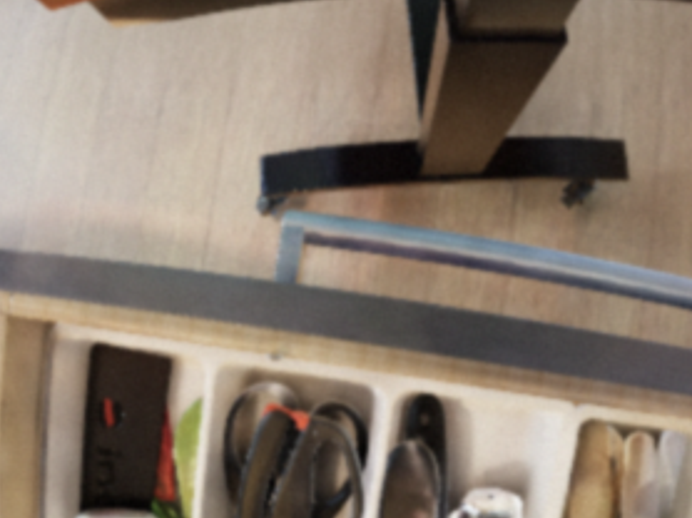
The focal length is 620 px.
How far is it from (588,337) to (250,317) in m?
0.132

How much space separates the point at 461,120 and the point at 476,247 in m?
0.458

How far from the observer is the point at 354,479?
0.992 ft

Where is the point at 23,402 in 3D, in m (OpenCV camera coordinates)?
(-0.173, 0.071, 0.291)

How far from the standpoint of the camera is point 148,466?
0.334 metres

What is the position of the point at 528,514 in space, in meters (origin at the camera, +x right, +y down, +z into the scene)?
(0.104, 0.140, 0.312)

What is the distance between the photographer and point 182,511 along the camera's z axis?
0.339 metres

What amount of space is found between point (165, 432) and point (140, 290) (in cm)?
13.3

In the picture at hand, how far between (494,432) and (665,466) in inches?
4.30

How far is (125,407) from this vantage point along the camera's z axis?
33.9 centimetres

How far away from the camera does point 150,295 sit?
24.1 cm

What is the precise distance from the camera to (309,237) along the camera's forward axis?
271 mm

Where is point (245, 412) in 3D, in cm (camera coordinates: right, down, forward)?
(-5.8, 8.7, 34.0)

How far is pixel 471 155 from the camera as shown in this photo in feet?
2.797

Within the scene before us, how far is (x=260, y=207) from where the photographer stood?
3.531 feet

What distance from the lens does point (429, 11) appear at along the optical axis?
1.010 m
